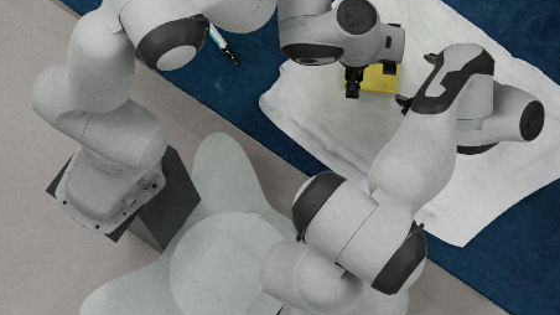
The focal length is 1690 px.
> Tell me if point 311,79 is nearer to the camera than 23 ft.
Yes
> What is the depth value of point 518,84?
It's 10.6 ft away.
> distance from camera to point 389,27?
It's roughly 10.0 ft from the lens.
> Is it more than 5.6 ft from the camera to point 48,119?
Yes
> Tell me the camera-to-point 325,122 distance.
10.6 ft.
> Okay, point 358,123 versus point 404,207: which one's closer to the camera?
Point 404,207 is nearer.
